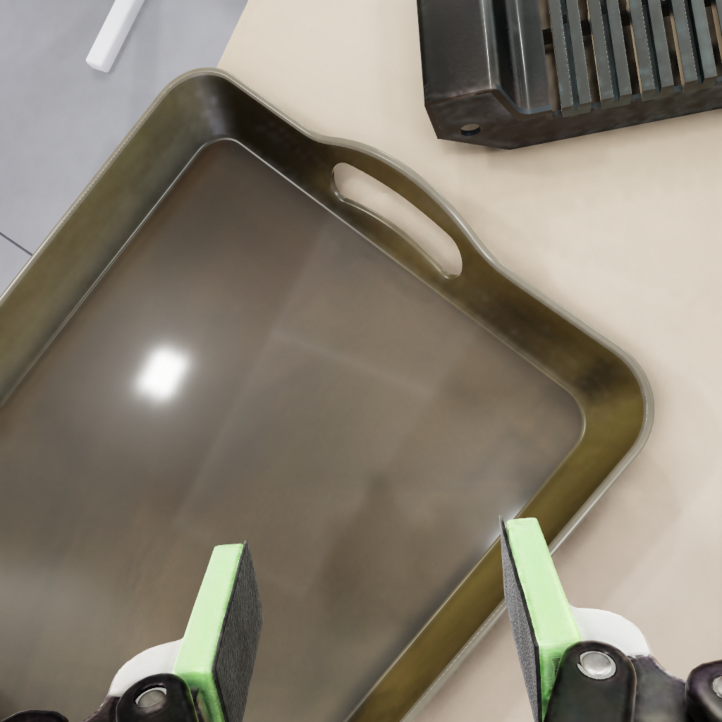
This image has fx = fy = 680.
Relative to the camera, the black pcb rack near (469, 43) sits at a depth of 10.8 inches.
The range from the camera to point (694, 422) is 10.6 inches.
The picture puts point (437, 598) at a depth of 11.2 inches.
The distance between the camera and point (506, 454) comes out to 11.3 inches.
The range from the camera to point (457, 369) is 11.8 inches.
